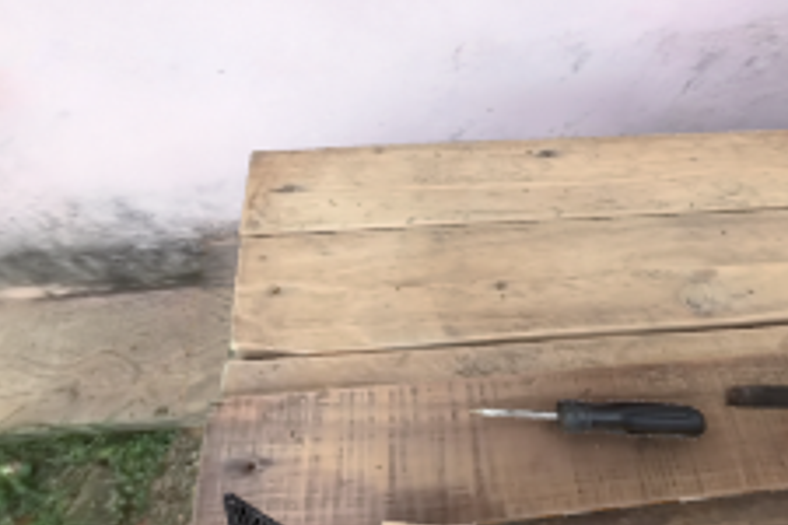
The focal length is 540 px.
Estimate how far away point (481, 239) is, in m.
0.43
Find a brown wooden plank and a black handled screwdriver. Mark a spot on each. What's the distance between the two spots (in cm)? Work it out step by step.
Brown wooden plank: pixel (320, 449), depth ~ 31.9 cm
Black handled screwdriver: pixel (607, 414), depth ~ 32.1 cm
Difference in the image plane ~ 17.2 cm
Depth difference = 32.1 - 31.9 = 0.2 cm
Total distance = sqrt(difference in the image plane**2 + depth difference**2) = sqrt(17.2**2 + 0.2**2) = 17.2 cm
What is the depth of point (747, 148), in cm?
50.5
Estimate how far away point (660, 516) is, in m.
0.32
